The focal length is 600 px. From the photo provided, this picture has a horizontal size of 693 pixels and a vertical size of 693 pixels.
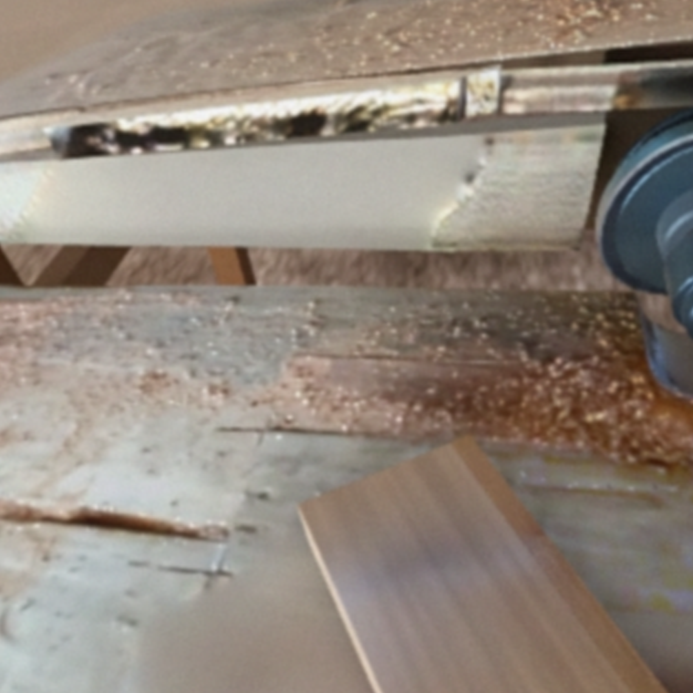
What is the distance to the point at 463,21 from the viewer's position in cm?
47.4

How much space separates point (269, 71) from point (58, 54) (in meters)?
0.293

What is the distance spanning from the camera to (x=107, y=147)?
46.6 cm

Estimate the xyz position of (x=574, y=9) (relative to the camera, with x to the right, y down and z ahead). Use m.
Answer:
(0.148, -0.204, 0.450)

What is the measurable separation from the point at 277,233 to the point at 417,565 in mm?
340

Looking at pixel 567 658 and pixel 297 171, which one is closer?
pixel 567 658

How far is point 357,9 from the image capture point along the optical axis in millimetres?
550

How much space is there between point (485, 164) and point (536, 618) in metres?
0.323

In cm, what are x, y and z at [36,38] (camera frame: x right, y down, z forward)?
(-32.1, -30.1, 72.1)

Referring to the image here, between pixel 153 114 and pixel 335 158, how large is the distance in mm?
123

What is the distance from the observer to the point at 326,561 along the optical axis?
216 mm

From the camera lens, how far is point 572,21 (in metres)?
0.430

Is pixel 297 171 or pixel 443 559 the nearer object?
pixel 443 559

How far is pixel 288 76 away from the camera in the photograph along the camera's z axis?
1.480 feet

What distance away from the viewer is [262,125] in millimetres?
433

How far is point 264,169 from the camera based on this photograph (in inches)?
18.64

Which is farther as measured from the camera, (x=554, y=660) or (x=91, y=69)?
(x=91, y=69)
